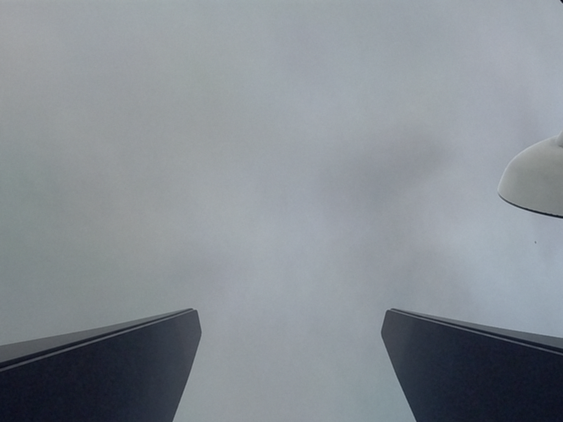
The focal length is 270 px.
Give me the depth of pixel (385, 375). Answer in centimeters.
21.8 centimeters

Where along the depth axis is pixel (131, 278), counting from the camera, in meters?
0.137 meters

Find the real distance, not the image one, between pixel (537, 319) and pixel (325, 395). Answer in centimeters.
37.9 centimeters

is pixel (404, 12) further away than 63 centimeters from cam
nope

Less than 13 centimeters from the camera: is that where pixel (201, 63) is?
nope

